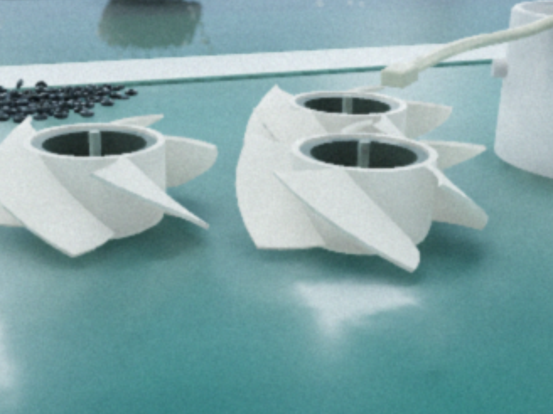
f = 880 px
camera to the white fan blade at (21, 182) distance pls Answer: 14.4 cm
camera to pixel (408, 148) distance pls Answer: 15.7 cm
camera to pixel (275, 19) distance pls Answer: 49.5 cm
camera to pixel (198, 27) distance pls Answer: 45.4 cm
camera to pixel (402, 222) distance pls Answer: 14.6 cm
